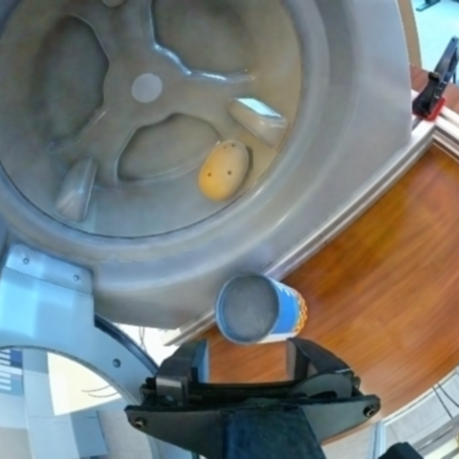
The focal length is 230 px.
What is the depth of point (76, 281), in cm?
14.4
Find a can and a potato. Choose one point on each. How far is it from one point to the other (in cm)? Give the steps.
Can: pixel (237, 302), depth ≈ 20.4 cm
Potato: pixel (231, 171), depth ≈ 18.9 cm
Offset across the image ≈ 11.7 cm
Depth offset = 20.4 - 18.9 = 1.5 cm
Distance = √(offset across the image² + depth offset²) = √(11.7² + 1.5²) = 11.8 cm
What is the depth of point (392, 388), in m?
0.143
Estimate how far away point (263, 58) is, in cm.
17.3
